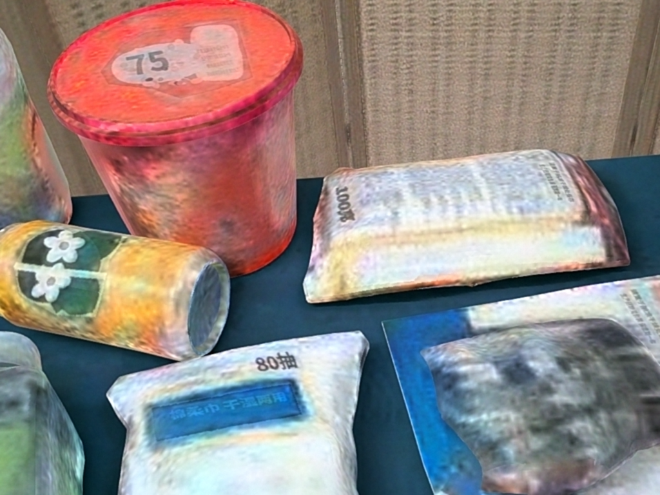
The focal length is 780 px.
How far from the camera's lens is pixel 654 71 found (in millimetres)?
1221

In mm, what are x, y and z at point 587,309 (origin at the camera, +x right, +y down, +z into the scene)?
(122, 30, 372)

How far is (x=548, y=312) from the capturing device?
37.3cm

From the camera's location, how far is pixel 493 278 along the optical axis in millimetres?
380

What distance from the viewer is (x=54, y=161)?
0.43 meters

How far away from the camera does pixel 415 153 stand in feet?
4.64

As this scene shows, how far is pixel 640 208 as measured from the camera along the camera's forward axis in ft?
1.39

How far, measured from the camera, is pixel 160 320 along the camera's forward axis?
1.114 ft

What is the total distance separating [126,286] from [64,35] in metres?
0.71

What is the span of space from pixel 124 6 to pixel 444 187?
730 millimetres

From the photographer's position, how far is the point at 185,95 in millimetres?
345

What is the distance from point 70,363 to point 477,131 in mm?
1083

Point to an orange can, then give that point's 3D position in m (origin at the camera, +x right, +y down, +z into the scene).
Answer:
(129, 304), at (-0.088, 0.025, 0.343)

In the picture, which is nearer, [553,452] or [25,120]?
[553,452]

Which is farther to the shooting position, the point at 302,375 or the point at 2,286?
the point at 2,286

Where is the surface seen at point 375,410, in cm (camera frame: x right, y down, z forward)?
(2.0, 7.2, 34.4)

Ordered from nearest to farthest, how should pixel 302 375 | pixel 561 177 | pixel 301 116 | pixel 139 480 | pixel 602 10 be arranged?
pixel 139 480 → pixel 302 375 → pixel 561 177 → pixel 602 10 → pixel 301 116

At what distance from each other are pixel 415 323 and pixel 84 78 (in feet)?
0.64
